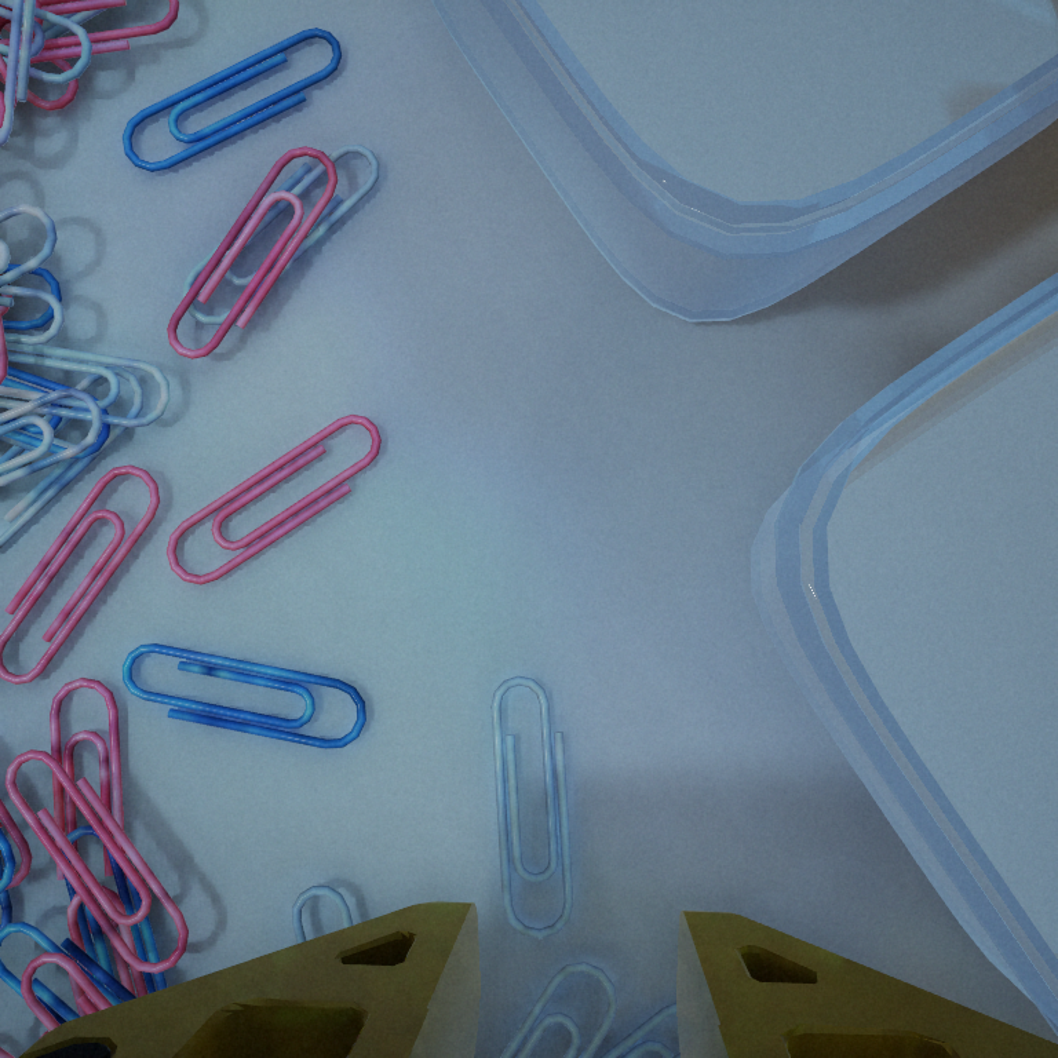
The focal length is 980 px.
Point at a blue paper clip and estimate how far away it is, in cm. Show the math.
Position in the image: (307, 33)
Edge pixels: (125, 154), (340, 47)
Size in pixels = sqrt((340 - 125)^2 + (154 - 47)^2) = 240 px
Actual size: about 3.1 cm
Distance from the camera = focal length * actual size / size in pixels = 980 * 3.1 / 240 = 12.7 cm
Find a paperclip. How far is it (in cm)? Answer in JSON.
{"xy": [548, 810], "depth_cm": 11.8}
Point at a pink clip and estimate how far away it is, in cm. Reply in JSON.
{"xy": [323, 433], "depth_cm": 12.2}
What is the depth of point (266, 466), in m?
0.123
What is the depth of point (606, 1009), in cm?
11.4
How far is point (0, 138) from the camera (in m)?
0.120
